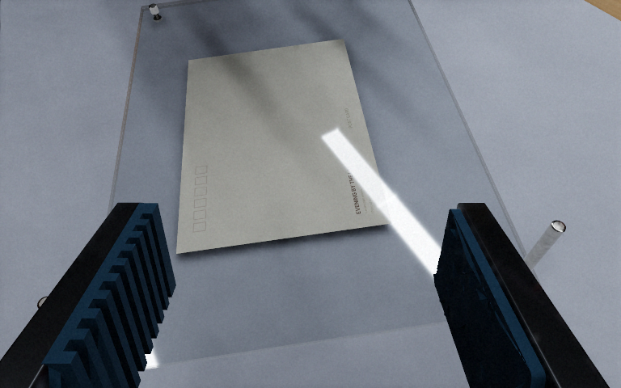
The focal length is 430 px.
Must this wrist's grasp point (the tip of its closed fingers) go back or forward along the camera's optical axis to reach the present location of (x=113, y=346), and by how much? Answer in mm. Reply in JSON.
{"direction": "back", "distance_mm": 27}

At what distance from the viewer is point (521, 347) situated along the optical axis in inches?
2.46

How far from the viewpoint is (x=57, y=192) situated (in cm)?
29.9

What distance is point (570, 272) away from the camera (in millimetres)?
241

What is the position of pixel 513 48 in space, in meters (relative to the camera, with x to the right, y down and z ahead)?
(0.163, -0.116, 0.348)

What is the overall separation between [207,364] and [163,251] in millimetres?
153

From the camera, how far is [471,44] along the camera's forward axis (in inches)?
13.95

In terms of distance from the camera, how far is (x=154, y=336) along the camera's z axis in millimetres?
92

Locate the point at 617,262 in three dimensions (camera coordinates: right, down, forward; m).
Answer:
(0.171, 0.038, 0.242)

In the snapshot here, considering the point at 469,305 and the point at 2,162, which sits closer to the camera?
the point at 469,305

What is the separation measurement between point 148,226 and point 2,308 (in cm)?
23.0

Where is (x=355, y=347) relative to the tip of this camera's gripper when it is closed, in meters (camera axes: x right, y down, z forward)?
(0.025, 0.068, 0.127)

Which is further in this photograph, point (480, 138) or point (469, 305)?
point (480, 138)

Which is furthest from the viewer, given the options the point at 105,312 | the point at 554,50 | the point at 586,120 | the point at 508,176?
the point at 554,50

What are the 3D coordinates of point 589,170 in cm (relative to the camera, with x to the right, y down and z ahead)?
(17.9, -1.5, 27.8)

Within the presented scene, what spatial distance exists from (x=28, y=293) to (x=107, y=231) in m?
0.221

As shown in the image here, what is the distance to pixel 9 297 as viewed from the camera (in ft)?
0.843

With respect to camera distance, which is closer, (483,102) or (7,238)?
(7,238)

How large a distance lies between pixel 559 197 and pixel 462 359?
22.4cm

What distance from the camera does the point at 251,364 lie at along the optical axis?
0.225 m

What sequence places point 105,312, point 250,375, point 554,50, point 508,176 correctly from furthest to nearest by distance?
1. point 554,50
2. point 508,176
3. point 250,375
4. point 105,312

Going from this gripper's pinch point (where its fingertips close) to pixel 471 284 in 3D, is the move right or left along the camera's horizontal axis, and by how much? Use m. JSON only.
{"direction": "right", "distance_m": 0.031}

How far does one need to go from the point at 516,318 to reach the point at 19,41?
48.0cm

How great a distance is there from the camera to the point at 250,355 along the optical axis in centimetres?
22.8

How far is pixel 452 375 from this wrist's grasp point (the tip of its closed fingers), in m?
0.158

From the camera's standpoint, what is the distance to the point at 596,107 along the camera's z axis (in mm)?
307

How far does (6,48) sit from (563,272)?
483mm
